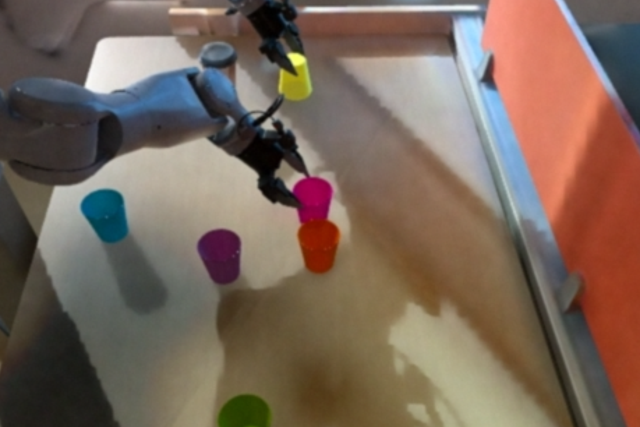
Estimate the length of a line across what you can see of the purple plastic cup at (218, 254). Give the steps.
Actual span ≈ 9.8 cm
Opposite edges: (218, 228), (218, 283)
Span in pixels = 283 - 228 = 55 px
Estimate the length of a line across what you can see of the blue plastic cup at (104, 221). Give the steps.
Actual span ≈ 10.0 cm
Opposite edges: (100, 189), (108, 242)
Span in pixels = sqrt((108 - 100)^2 + (242 - 189)^2) = 54 px
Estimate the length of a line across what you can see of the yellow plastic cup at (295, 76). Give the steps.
Actual span ≈ 10.3 cm
Opposite edges: (295, 53), (295, 100)
Span in pixels = 100 - 53 = 47 px
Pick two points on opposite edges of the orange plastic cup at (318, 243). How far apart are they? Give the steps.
Actual span ≈ 9.9 cm
Opposite edges: (318, 219), (318, 273)
Span in pixels = 273 - 219 = 54 px
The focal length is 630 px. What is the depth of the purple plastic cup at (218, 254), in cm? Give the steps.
Depth = focal length * actual span / span in pixels = 630 * 9.8 / 55 = 112.3 cm
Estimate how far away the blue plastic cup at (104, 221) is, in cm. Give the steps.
Depth = focal length * actual span / span in pixels = 630 * 10.0 / 54 = 116.7 cm
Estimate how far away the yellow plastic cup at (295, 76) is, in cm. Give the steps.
Depth = focal length * actual span / span in pixels = 630 * 10.3 / 47 = 138.1 cm
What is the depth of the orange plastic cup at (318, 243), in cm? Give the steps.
Depth = focal length * actual span / span in pixels = 630 * 9.9 / 54 = 115.5 cm
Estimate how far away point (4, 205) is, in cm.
115.9
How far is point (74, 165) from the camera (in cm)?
78.0
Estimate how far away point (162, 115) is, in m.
0.900
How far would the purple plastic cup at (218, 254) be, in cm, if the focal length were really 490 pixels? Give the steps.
Depth = focal length * actual span / span in pixels = 490 * 9.8 / 55 = 87.3 cm
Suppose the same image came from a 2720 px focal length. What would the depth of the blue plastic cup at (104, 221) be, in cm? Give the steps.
Depth = focal length * actual span / span in pixels = 2720 * 10.0 / 54 = 503.7 cm
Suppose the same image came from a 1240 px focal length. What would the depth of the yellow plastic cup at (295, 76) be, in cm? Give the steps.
Depth = focal length * actual span / span in pixels = 1240 * 10.3 / 47 = 271.7 cm
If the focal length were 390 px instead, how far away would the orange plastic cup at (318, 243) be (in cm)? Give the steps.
Depth = focal length * actual span / span in pixels = 390 * 9.9 / 54 = 71.5 cm
